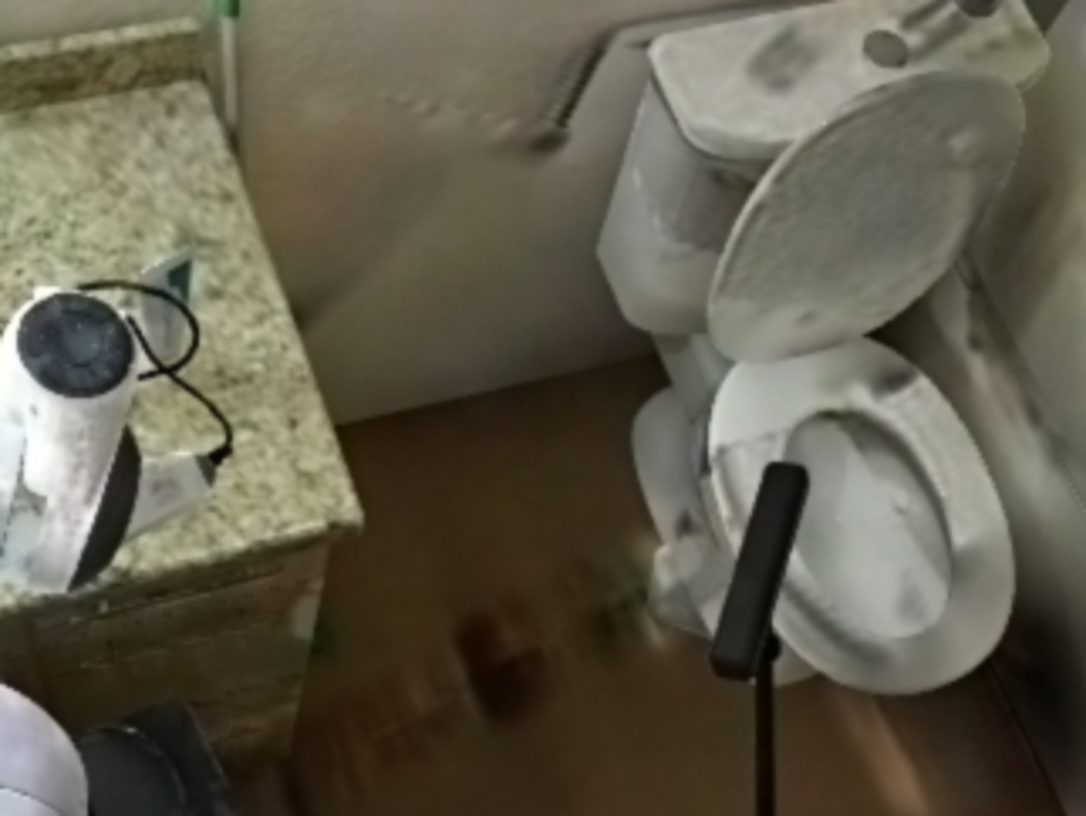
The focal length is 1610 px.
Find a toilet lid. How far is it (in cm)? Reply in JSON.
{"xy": [898, 156], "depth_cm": 194.3}
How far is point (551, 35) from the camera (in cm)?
188.5
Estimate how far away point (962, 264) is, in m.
2.44
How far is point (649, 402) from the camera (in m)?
2.66
